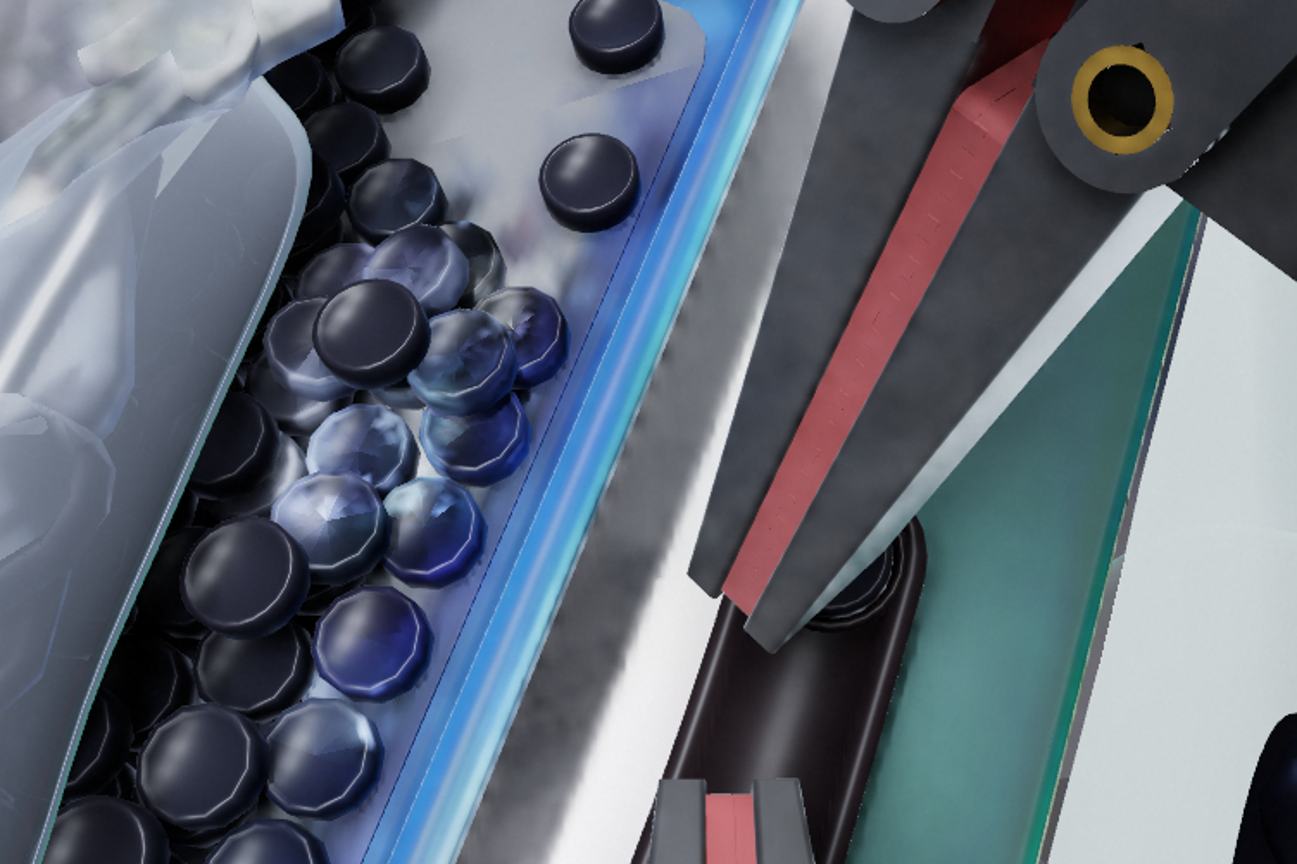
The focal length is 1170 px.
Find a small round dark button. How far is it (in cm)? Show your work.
Position in the image: (611, 183)
Edges: (541, 195), (639, 170)
Apparent size = sqrt((639 - 541)^2 + (195 - 170)^2) = 101 px
Physical size ≈ 1.6 cm
Depth = focal length * physical size / apparent size = 1170 * 1.6 / 101 = 18.5 cm
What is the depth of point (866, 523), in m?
0.109
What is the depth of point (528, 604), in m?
0.131
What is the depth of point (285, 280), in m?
0.194
